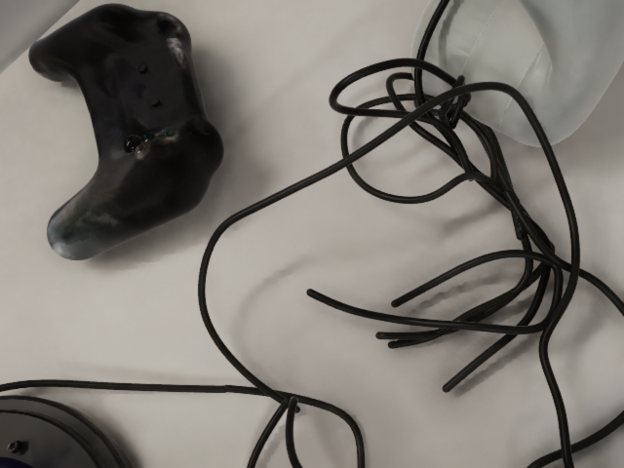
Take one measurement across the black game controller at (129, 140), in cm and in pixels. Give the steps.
Actual size ≈ 13.5 cm
Edges: (116, 2), (139, 234)
Size in pixels = √((139 - 116)² + (234 - 2)²) = 233 px
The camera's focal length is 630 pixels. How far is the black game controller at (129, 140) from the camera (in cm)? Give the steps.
Distance from the camera = focal length · actual size / size in pixels = 630 · 13.5 / 233 = 36.5 cm
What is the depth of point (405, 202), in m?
0.325
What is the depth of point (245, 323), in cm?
34.4
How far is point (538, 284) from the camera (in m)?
0.310
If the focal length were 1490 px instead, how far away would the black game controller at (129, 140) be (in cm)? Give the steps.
Distance from the camera = focal length · actual size / size in pixels = 1490 · 13.5 / 233 = 86.3 cm
